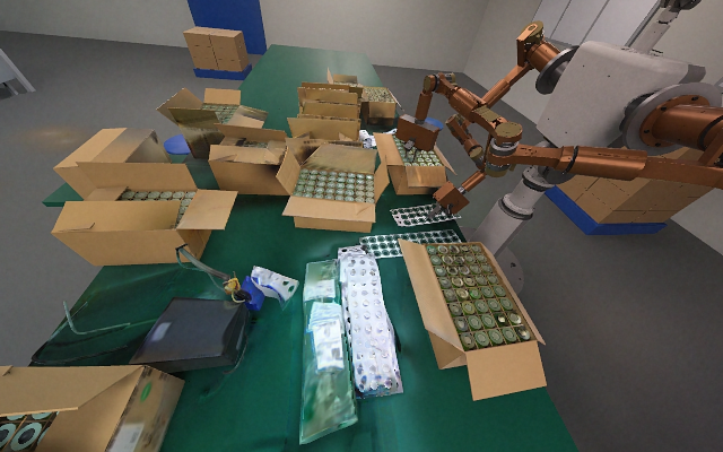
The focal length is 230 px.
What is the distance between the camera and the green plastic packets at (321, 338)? about 23.7 inches
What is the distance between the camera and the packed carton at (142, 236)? about 25.3 inches
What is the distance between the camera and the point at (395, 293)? about 29.4 inches
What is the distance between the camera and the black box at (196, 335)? about 20.5 inches
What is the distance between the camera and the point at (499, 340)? about 20.8 inches
